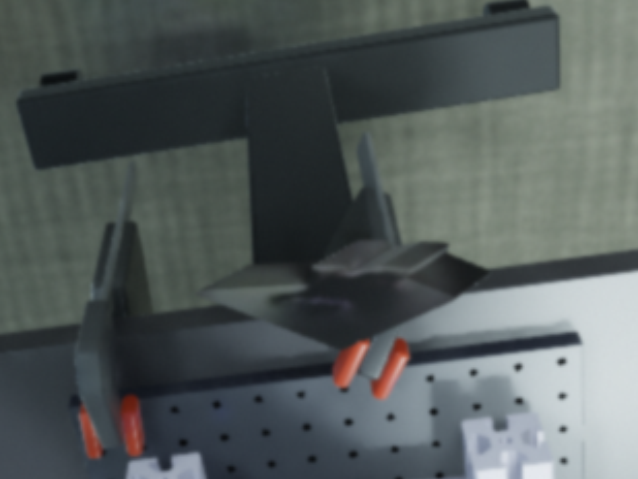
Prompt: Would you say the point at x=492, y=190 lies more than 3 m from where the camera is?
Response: Nope.

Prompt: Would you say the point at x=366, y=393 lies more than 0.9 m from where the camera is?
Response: Nope.

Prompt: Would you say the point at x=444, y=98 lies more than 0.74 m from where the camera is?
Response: Yep.

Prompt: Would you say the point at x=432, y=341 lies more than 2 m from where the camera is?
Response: Nope.

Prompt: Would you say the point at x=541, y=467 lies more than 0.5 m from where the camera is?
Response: Yep.

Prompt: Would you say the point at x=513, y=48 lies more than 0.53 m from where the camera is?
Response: Yep.

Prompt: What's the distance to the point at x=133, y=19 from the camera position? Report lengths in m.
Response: 1.29 m.

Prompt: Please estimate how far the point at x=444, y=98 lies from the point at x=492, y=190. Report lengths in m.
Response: 0.22 m.

